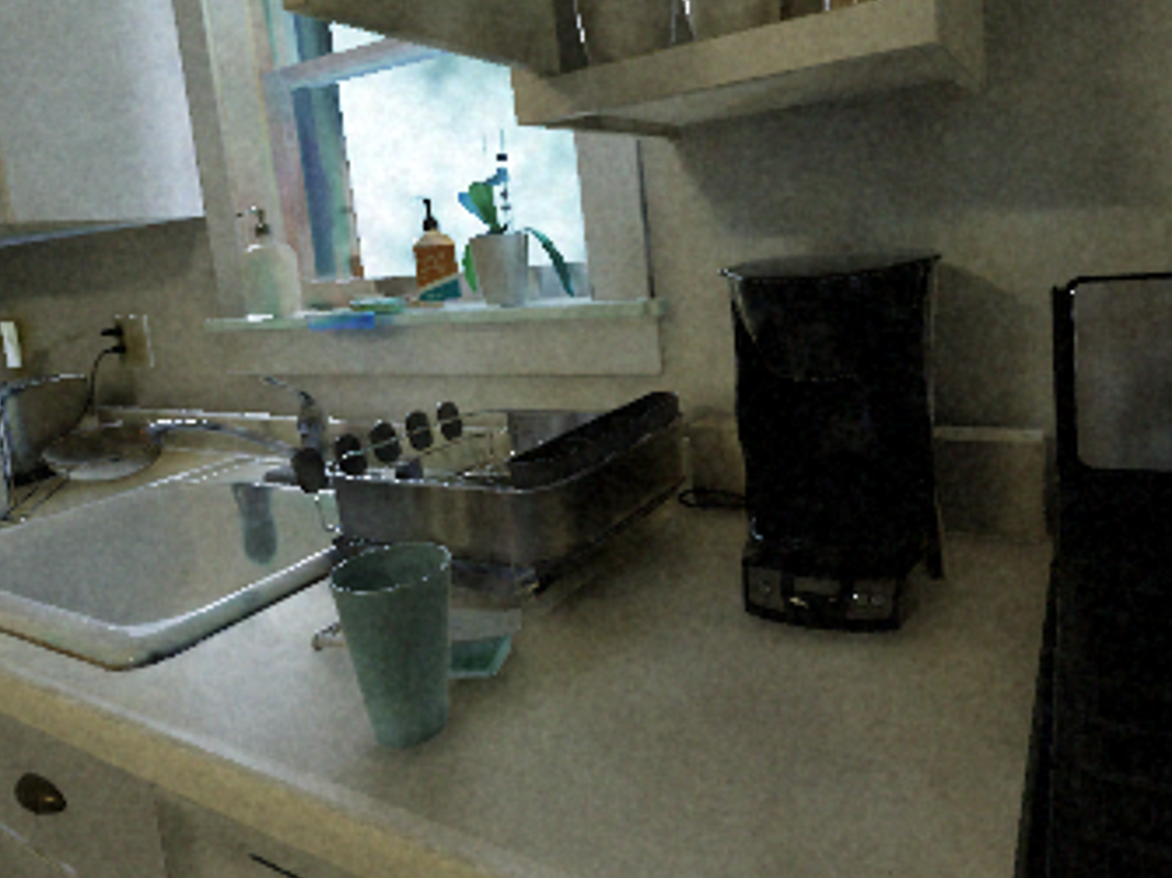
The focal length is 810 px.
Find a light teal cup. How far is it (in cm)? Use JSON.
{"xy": [411, 659], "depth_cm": 57.7}
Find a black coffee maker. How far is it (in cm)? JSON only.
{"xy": [813, 365], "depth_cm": 73.0}
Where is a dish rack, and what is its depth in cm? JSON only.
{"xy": [596, 508], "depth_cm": 80.1}
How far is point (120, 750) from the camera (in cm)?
65.5
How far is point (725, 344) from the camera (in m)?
1.047
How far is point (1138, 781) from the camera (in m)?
0.443
